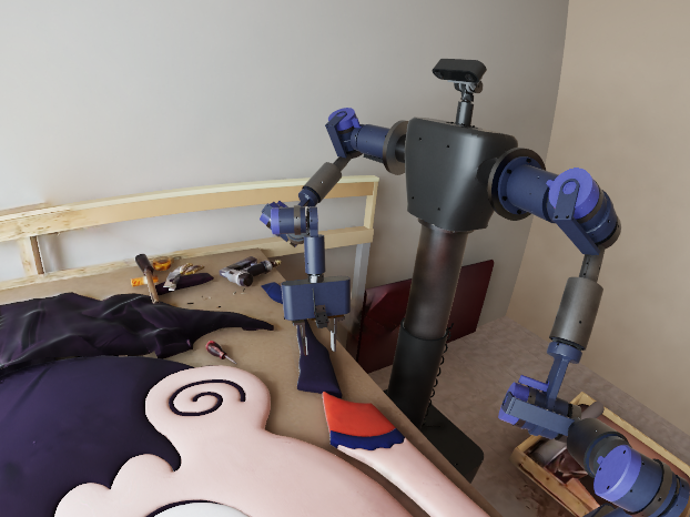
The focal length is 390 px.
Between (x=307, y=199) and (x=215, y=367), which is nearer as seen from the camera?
(x=215, y=367)

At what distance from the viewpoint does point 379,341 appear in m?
2.374

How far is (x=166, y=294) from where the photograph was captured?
1.217 metres

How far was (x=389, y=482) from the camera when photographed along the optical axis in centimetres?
66.3

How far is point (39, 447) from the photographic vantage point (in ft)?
1.832

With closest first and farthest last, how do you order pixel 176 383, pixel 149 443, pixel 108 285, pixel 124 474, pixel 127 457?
pixel 124 474 → pixel 127 457 → pixel 149 443 → pixel 176 383 → pixel 108 285

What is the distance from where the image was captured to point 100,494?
51.5 cm

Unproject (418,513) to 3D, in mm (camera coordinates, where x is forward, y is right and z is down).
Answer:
(598, 131, 459)

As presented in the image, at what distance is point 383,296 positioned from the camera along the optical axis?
2230 mm

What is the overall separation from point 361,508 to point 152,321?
74.3 centimetres

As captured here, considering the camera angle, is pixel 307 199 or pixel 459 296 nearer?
pixel 307 199

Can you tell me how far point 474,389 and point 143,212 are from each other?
2158mm

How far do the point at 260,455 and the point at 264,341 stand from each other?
415 mm

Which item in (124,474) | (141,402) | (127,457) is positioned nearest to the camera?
(124,474)

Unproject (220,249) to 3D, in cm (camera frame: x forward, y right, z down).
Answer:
(155.5, -51.0, -4.0)

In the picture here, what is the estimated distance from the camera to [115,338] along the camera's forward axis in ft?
2.979

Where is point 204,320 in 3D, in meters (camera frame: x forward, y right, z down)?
(1.054, -0.397, 0.172)

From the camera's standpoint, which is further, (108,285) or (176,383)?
(108,285)

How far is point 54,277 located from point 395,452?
1335 millimetres

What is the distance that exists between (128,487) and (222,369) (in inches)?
14.97

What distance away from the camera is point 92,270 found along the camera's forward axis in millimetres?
1288

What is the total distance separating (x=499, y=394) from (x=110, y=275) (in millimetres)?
2308

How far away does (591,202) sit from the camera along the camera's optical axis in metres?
0.587
